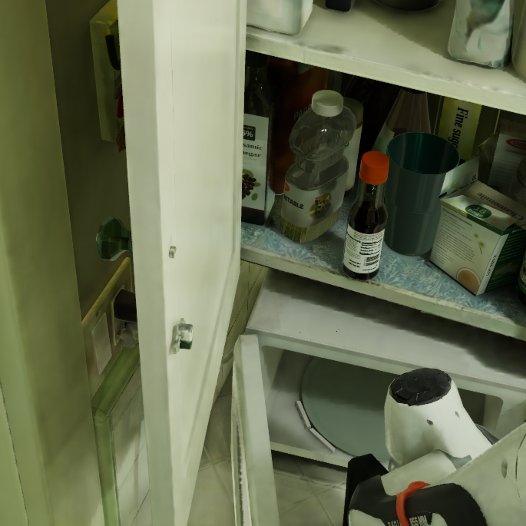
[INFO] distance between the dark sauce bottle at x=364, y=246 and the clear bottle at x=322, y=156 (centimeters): 11.7
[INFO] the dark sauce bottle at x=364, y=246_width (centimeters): 4.5
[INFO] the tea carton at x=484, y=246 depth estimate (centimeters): 107.2
